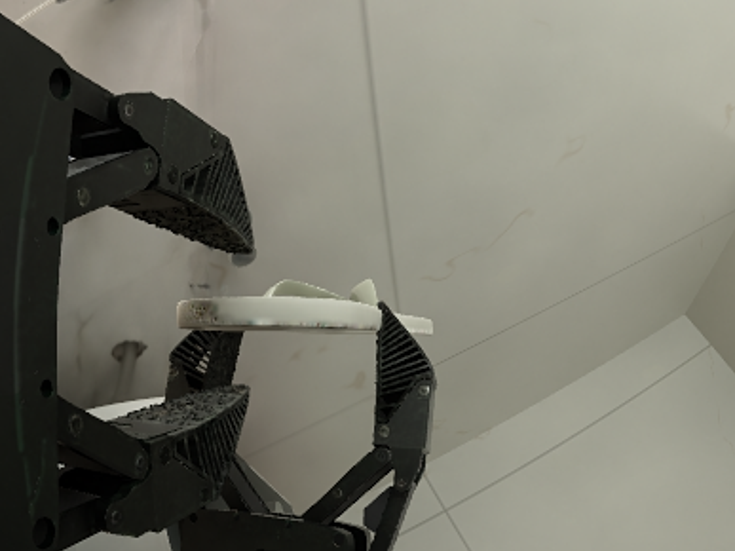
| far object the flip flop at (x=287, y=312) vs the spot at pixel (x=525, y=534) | The spot at pixel (x=525, y=534). |
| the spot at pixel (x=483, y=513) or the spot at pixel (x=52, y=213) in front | The spot at pixel (x=52, y=213). |
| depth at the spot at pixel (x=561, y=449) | 169.9 cm. |
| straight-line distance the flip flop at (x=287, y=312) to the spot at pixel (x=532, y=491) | 169.8 cm. |
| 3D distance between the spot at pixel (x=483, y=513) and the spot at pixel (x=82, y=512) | 173.1 cm. |
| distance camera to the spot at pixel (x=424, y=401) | 23.1 cm. |
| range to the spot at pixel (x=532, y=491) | 162.4 cm. |
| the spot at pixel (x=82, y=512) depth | 9.6 cm. |
